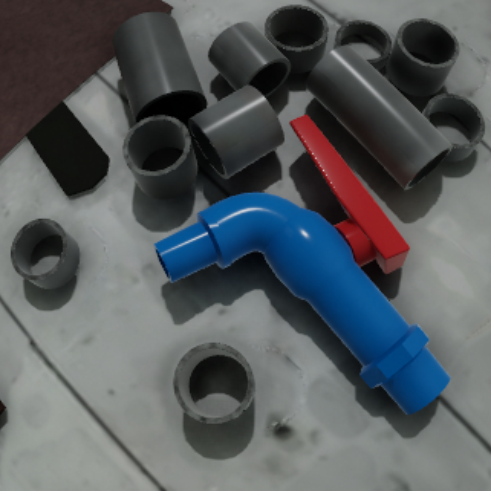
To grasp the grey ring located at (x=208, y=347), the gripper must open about 2.5 centimeters.
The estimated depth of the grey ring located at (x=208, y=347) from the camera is 16.2 centimeters.
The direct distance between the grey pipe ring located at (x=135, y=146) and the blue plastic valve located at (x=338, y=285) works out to 9.1 centimeters.
